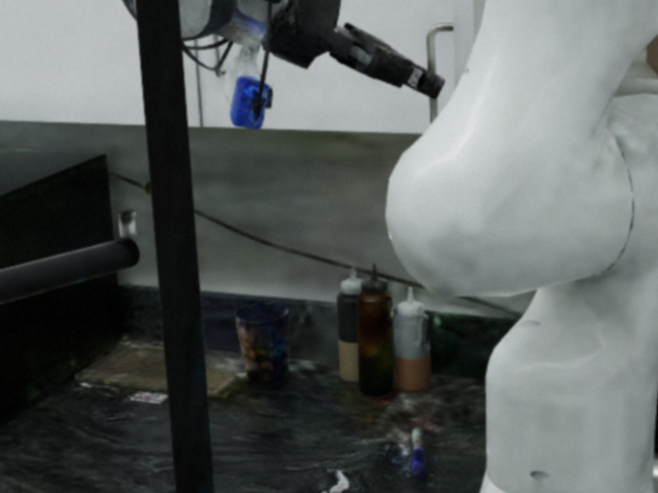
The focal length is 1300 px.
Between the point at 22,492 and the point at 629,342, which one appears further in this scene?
the point at 22,492

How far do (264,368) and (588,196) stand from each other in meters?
1.344

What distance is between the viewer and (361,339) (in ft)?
6.542

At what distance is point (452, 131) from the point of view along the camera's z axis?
76.2 centimetres

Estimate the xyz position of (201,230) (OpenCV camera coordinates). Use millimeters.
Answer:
(-216, -27, 2204)

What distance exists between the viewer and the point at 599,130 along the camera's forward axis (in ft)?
2.484

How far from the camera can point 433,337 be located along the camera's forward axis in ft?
6.793

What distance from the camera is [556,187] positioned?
74.9 centimetres

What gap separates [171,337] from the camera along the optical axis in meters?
0.946

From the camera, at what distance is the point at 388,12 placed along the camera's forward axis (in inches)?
64.21

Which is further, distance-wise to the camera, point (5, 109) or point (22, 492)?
point (5, 109)

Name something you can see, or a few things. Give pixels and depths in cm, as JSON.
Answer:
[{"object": "tumbler", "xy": [270, 362], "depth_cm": 206.2}, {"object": "squeeze bottle", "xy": [406, 367], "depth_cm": 200.9}]

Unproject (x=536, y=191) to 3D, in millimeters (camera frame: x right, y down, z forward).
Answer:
(118, -31, 747)

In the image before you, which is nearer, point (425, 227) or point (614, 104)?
point (425, 227)

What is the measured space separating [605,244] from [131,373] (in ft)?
4.748

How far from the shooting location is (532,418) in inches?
32.45

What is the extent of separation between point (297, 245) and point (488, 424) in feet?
4.235

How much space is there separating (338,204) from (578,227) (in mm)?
1335
